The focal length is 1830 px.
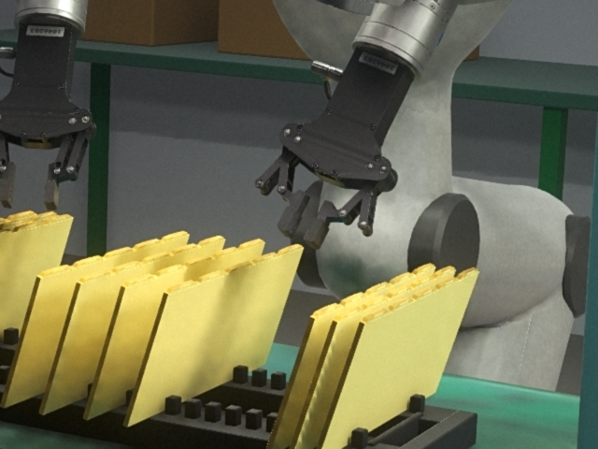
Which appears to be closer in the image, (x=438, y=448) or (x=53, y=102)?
(x=438, y=448)

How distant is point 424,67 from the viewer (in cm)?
134.9

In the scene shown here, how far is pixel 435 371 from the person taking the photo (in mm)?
1407

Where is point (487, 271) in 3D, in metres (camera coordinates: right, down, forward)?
(0.181, 0.045, 1.764)

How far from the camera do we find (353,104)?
4.389 ft

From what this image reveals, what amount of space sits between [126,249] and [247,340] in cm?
11.9

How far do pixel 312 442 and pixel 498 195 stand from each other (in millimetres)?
638

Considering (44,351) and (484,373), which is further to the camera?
(484,373)

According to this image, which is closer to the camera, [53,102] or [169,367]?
[169,367]

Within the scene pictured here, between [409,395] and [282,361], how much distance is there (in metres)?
0.256

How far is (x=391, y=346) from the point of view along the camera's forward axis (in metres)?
1.278

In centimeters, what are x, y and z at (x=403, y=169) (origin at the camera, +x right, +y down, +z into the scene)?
(9.4, -4.9, 164.9)

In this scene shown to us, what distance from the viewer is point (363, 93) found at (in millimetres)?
1339

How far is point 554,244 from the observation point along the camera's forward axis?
1.913 meters

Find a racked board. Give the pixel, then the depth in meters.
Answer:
[383,357], 1.273 meters

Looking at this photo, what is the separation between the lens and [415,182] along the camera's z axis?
165.3cm

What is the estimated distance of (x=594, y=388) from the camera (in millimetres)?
592

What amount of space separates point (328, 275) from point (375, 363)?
42.8 centimetres
